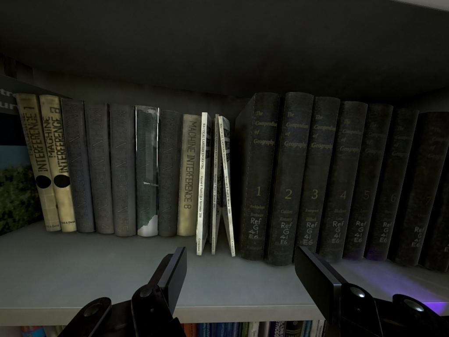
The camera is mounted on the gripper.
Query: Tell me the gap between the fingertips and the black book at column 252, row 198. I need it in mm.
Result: The gap is 122 millimeters.
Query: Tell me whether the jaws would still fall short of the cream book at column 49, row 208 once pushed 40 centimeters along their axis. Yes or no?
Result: no
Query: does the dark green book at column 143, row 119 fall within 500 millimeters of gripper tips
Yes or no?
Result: yes
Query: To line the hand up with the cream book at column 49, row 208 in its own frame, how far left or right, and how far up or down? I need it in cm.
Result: The in-plane displacement from the gripper axis to the cream book at column 49, row 208 amounts to 34.3 centimeters to the left and 1.2 centimeters down.
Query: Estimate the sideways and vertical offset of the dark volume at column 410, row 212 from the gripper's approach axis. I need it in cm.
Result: Move 32.8 centimeters to the right and 1.6 centimeters down.
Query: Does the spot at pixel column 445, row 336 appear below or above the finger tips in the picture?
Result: The spot at pixel column 445, row 336 appears below the finger tips in the picture.
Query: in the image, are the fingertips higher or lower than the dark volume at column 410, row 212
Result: In the image, the fingertips appear lower than the dark volume at column 410, row 212.
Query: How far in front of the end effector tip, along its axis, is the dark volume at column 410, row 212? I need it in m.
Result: About 0.136 meters along the axis.
